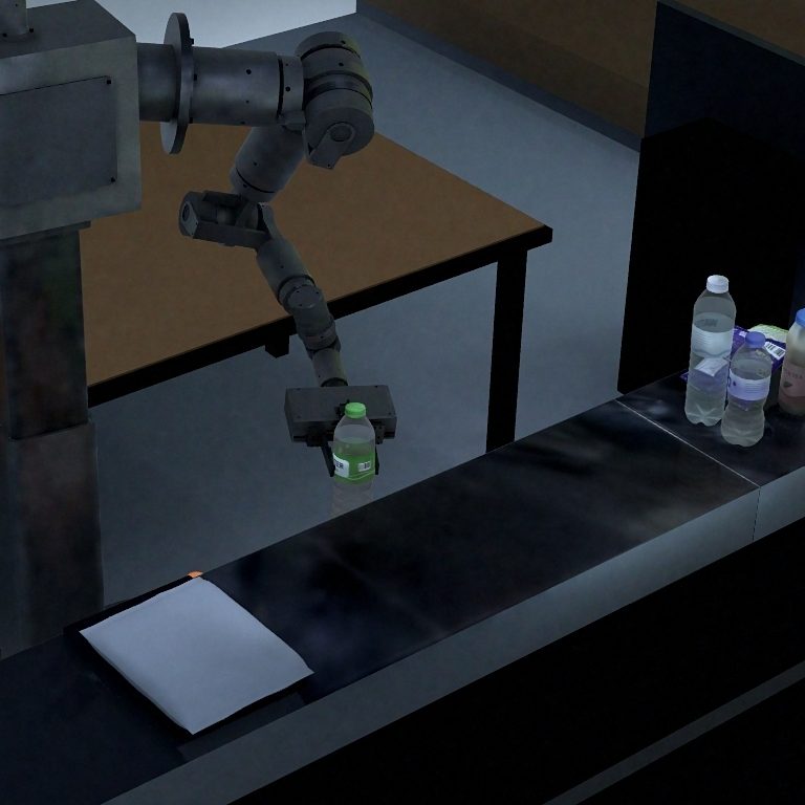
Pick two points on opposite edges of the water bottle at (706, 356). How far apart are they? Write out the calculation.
Actual size ≈ 5.9 cm
Edge pixels: (689, 355), (729, 359)
Apparent size = √((729 - 689)² + (359 - 355)²) = 40 px
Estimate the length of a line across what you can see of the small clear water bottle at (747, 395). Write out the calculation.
Actual size ≈ 6.0 cm
Edge pixels: (727, 392), (767, 398)
Apparent size = √((767 - 727)² + (398 - 392)²) = 40 px
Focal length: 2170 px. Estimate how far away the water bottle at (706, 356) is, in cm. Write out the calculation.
Distance = focal length · actual size / apparent size = 2170 · 5.9 / 40 = 320.1 cm
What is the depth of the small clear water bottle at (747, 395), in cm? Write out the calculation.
Distance = focal length · actual size / apparent size = 2170 · 6.0 / 40 = 325.5 cm
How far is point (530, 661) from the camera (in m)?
3.030
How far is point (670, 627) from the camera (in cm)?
322.2
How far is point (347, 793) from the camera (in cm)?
289.0
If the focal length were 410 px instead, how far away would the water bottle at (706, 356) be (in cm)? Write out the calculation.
Distance = focal length · actual size / apparent size = 410 · 5.9 / 40 = 60.5 cm
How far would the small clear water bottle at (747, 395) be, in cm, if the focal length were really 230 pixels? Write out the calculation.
Distance = focal length · actual size / apparent size = 230 · 6.0 / 40 = 34.5 cm
